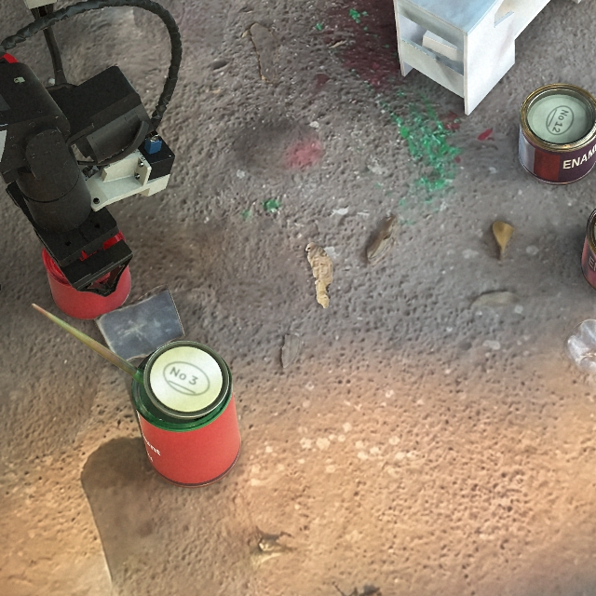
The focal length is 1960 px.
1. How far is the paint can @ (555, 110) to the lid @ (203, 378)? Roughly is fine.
48cm.
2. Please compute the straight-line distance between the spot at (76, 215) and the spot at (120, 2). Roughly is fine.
23cm.
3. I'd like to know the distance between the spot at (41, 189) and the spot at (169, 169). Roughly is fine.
16cm.
